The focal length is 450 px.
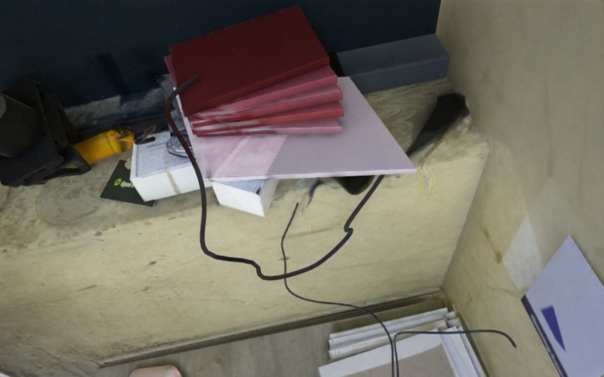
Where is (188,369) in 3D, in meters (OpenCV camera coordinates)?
(-0.198, 0.317, 0.785)

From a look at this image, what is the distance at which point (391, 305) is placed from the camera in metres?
0.820

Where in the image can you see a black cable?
[167,115]

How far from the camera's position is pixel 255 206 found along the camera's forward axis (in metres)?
0.489

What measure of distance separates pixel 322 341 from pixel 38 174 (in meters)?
0.530

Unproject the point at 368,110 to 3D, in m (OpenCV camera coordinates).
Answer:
(0.069, -0.081, 0.466)

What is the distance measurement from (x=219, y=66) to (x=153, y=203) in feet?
0.609

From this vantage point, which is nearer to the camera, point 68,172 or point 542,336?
point 542,336

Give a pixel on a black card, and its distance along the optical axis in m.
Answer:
[117,188], 0.544 m

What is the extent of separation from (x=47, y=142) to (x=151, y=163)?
0.102 meters

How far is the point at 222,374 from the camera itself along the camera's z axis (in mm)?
775

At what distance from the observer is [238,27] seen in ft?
1.588

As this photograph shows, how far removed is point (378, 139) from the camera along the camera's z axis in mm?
441

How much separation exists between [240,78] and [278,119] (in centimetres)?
5.2

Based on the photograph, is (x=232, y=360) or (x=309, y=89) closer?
(x=309, y=89)

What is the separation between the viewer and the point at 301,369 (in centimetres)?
76.8

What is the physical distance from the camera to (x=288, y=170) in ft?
1.400

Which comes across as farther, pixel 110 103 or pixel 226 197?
pixel 110 103

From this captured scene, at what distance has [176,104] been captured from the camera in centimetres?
50.7
